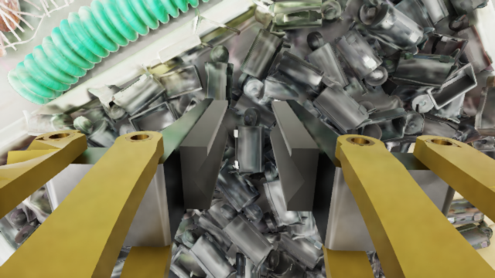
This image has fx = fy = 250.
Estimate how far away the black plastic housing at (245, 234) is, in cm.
13.6
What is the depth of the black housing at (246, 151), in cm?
14.2
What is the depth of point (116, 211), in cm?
3.1
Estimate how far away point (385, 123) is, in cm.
14.6
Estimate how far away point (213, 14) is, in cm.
14.7
